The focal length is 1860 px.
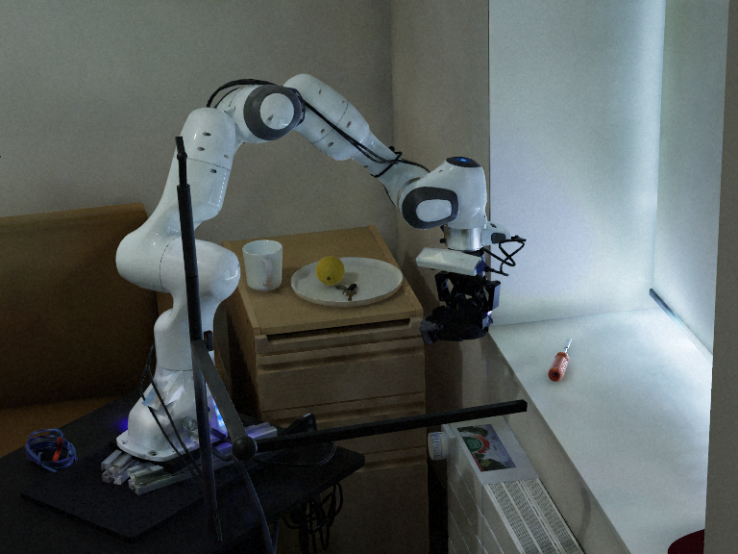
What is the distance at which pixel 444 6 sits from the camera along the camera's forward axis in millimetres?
4144

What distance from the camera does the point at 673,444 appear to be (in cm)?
351.3

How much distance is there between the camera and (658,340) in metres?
3.945

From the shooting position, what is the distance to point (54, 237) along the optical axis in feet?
14.682

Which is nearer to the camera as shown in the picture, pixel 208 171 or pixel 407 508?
pixel 208 171

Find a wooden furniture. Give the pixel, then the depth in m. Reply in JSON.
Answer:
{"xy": [359, 331], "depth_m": 4.222}

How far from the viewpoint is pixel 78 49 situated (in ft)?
15.092

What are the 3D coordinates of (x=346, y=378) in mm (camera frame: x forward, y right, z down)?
(4245, -52, 231)

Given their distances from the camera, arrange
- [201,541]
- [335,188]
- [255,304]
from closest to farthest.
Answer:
[201,541], [255,304], [335,188]

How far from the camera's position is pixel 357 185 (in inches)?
192.40

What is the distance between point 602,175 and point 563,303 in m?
0.299

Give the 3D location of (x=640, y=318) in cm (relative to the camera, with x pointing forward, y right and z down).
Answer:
(405.4, 59.2, 9.1)

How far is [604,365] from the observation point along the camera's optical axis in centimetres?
383.9

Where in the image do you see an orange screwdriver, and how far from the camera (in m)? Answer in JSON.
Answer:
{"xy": [553, 374], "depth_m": 3.779}

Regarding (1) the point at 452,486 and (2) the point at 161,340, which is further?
(1) the point at 452,486

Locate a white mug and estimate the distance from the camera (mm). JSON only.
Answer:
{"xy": [268, 273], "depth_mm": 4288}

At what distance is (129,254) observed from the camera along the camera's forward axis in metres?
3.454

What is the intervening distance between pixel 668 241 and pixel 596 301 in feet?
0.755

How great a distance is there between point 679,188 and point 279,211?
1.353 meters

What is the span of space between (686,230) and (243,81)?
0.982 meters

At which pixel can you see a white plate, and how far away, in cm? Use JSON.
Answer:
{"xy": [384, 275], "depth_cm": 441.3}

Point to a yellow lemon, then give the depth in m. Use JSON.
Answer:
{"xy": [329, 270], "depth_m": 4.329}
